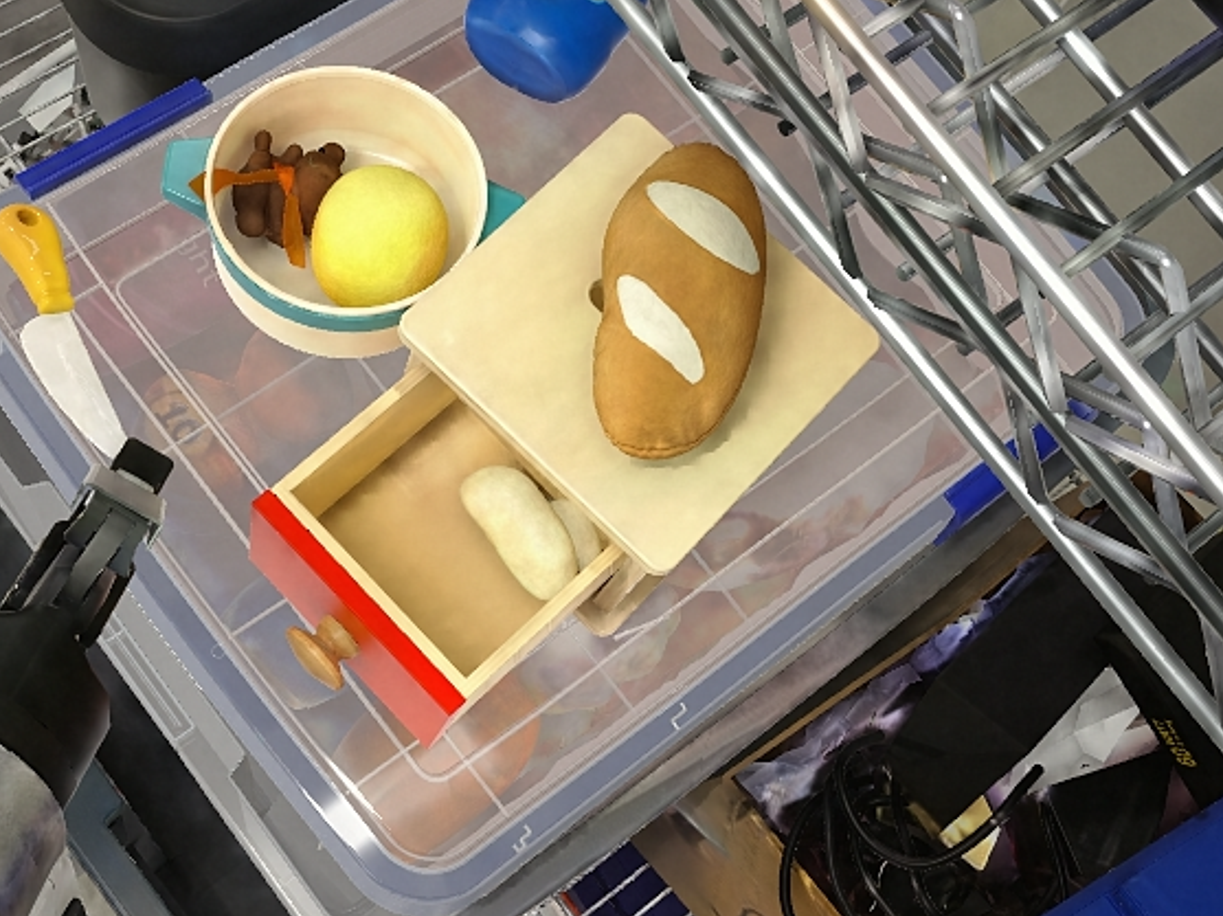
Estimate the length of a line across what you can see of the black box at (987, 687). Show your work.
Actual span ≈ 5.7 cm
Opposite edges: (956, 656), (1040, 741)
Apparent span = √((1040 − 956)² + (741 − 656)²) = 120 px
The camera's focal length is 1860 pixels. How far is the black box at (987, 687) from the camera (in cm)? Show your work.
Depth = focal length × actual span ÷ apparent span = 1860 × 5.7 ÷ 120 = 88.3 cm
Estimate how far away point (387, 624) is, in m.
0.720
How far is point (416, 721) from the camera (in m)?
0.772
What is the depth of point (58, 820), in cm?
61.7
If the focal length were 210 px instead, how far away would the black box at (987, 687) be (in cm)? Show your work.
Depth = focal length × actual span ÷ apparent span = 210 × 5.7 ÷ 120 = 10.0 cm
